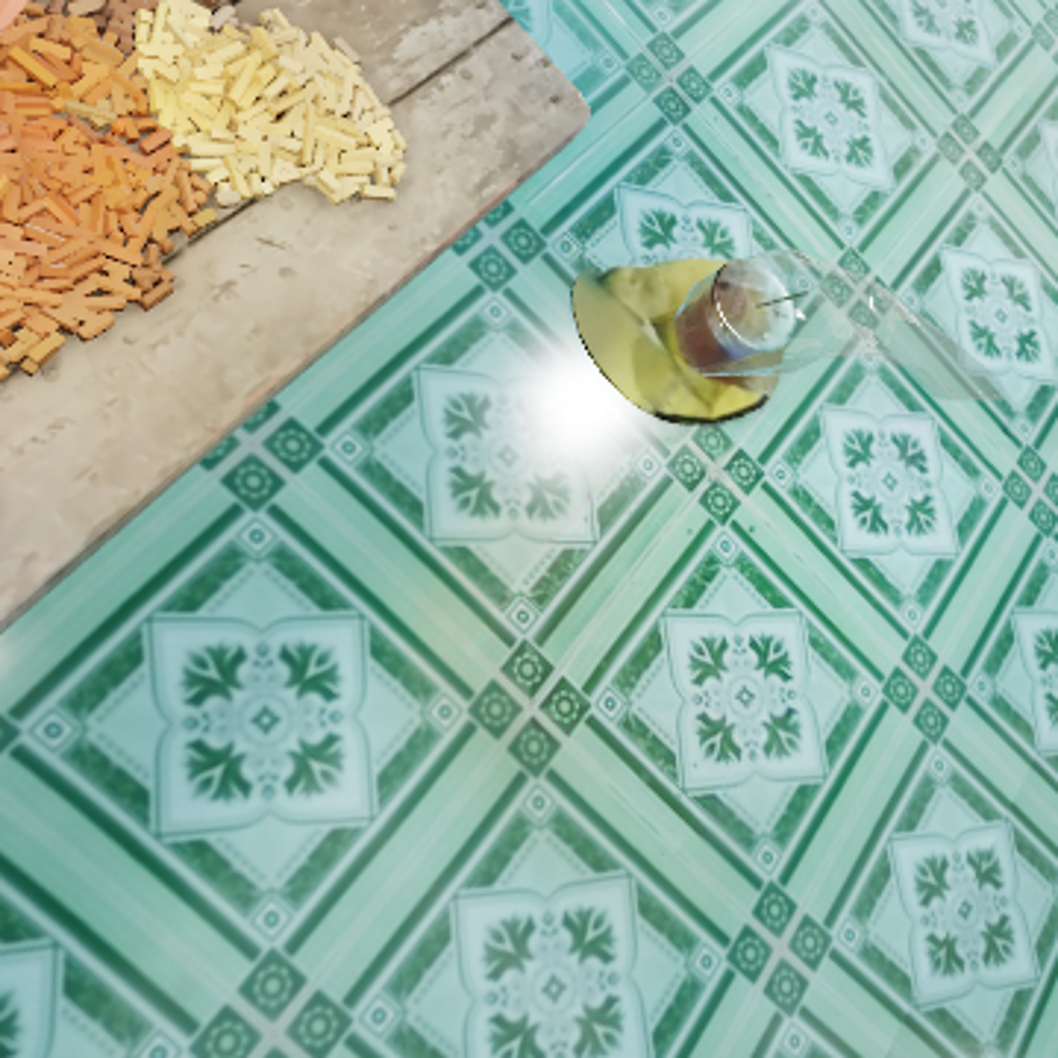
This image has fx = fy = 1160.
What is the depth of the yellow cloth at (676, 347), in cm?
115.3
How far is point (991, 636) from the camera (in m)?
1.243
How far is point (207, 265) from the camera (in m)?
0.618
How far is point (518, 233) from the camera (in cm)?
110.3
